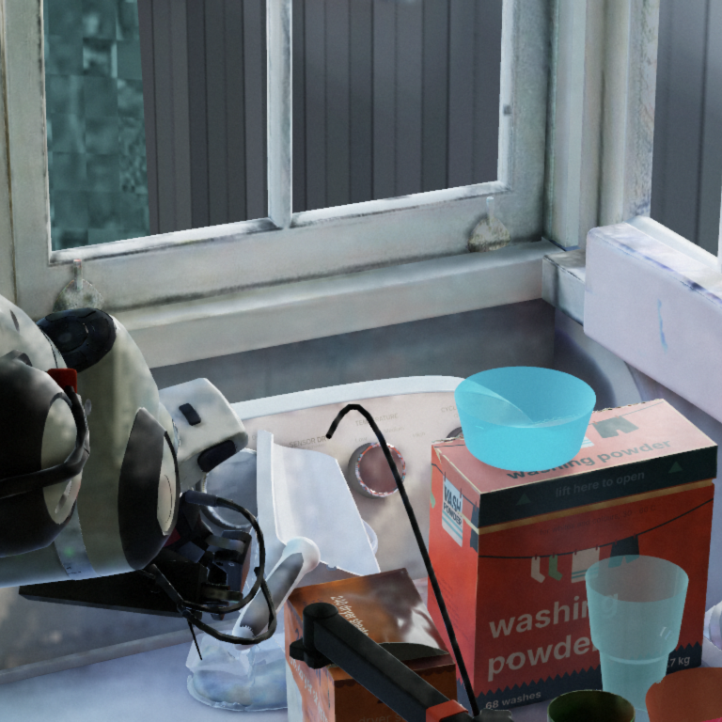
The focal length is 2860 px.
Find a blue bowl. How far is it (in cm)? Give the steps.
Location: (520, 407)
Endpoints: (459, 419), (590, 419)
Span in the image = 590 - 459 = 131 px
Physical span: about 10.8 cm
Depth = focal length * physical span / span in the image = 2860 * 10.8 / 131 = 235.8 cm
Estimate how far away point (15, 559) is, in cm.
191.1
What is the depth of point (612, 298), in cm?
280.4
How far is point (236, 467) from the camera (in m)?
2.569
